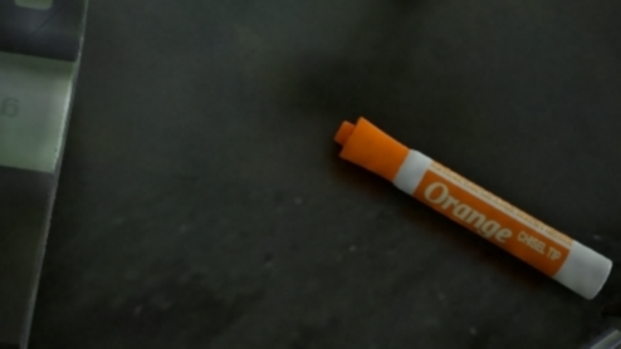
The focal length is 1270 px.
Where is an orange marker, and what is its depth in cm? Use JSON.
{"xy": [463, 196], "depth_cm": 50.0}
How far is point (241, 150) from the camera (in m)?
0.514
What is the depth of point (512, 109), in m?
0.543
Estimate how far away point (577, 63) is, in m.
0.560
